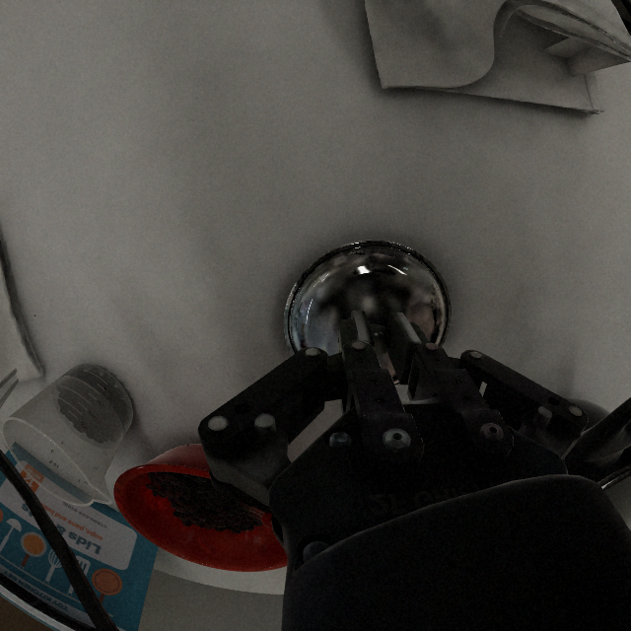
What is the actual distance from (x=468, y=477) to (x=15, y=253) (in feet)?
1.027

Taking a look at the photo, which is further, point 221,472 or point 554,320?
point 554,320

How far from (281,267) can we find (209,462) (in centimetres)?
12.5

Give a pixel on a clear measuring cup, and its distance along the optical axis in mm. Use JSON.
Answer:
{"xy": [74, 467], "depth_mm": 186}

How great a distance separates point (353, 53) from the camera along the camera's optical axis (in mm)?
137

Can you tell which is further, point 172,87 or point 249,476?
point 172,87

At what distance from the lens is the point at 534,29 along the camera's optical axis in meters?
0.113

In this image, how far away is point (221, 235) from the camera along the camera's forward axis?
17.7 cm

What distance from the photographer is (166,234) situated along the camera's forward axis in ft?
0.577

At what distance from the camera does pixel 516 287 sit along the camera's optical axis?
188 mm

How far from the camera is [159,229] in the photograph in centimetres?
17.5

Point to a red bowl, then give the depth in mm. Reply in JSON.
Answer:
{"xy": [158, 530], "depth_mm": 226}

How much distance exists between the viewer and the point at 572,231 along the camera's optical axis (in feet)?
0.564

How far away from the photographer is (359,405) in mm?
85

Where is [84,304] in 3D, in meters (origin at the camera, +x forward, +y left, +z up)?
(0.192, 0.168, 0.008)

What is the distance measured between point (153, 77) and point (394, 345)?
0.208m

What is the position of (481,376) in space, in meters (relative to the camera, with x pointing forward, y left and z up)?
(0.110, -0.063, -0.023)

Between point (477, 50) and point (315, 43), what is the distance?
88 mm

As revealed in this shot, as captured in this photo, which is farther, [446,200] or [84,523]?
[84,523]
